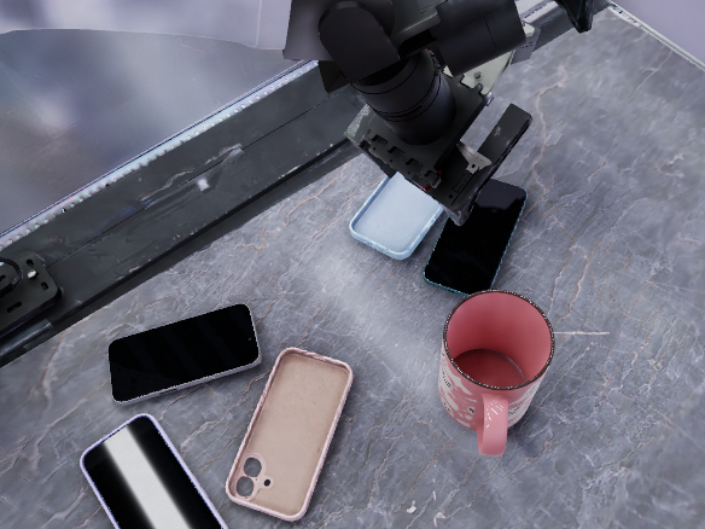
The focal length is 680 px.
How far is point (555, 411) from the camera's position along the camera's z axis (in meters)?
0.618

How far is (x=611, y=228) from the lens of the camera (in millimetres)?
714

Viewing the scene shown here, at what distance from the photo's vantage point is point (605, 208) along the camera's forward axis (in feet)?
2.389

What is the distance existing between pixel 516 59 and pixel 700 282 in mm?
314

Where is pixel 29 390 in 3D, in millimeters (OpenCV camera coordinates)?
(-316, 124, 666)

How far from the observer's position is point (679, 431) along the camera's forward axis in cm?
60.1

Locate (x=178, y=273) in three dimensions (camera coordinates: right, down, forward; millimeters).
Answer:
(-186, 10, 723)

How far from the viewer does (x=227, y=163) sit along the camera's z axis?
31.15 inches

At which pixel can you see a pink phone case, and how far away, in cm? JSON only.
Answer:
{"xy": [292, 464], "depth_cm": 60.6}

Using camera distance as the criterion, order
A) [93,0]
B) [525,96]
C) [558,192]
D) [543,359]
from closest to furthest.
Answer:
1. [93,0]
2. [543,359]
3. [558,192]
4. [525,96]

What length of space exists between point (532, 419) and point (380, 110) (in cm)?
31.7

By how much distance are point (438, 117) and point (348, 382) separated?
261mm

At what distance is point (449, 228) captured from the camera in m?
0.717

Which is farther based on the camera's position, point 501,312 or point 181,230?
point 181,230

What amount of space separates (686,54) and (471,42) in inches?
23.18

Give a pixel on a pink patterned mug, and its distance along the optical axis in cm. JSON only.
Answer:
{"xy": [473, 367], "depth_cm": 64.1}

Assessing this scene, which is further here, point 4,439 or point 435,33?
point 4,439

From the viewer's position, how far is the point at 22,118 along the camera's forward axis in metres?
0.846

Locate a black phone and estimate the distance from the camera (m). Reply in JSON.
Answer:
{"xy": [187, 341], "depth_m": 0.670}

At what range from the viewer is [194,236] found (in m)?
0.751
